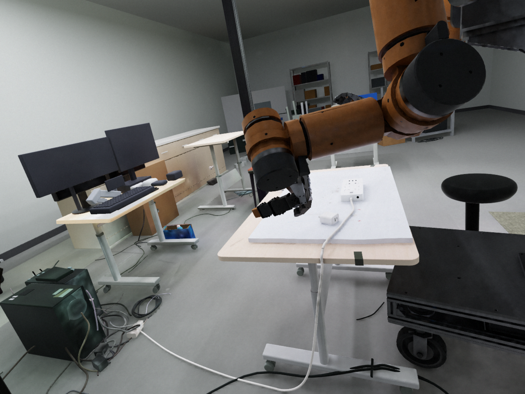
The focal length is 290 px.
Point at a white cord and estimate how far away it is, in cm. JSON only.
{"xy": [258, 384], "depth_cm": 117.7}
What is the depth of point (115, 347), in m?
1.526
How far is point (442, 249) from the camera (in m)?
1.174
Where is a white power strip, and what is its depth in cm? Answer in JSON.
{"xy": [352, 193], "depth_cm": 112.7}
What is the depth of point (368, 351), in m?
1.244
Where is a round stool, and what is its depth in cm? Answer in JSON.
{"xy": [464, 191], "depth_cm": 136.6}
